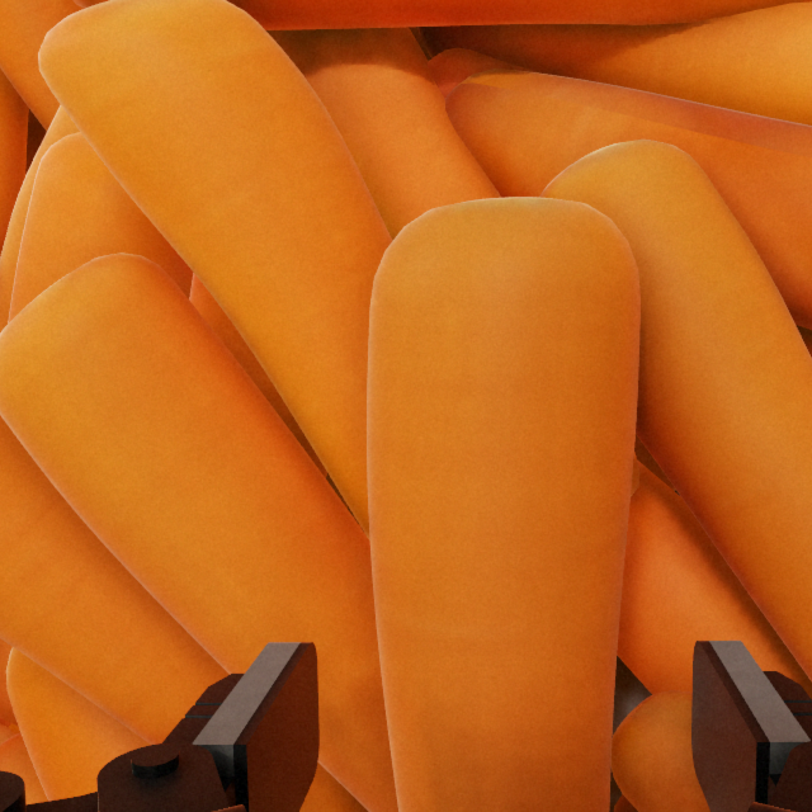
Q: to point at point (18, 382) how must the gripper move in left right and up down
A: Shift 0.086 m left and 0.049 m up.
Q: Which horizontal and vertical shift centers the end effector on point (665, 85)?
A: 0.034 m right and 0.110 m up.
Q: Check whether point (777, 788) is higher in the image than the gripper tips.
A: No.
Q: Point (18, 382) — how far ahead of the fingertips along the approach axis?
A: Roughly 0.023 m.
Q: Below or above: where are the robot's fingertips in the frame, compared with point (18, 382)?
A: The robot's fingertips appear below point (18, 382) in the frame.
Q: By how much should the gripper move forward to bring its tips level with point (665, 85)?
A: 0.067 m ahead.
